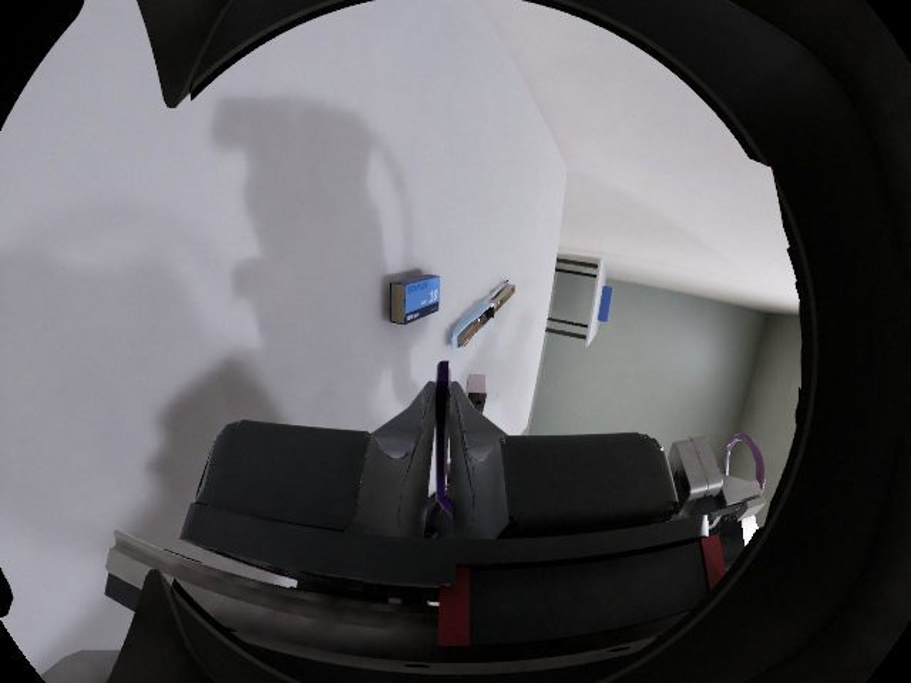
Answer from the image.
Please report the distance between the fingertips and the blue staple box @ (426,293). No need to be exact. Approx. 13 cm.
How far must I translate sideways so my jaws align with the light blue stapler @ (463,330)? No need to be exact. 1 cm right.
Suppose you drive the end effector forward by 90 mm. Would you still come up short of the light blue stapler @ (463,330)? Yes.
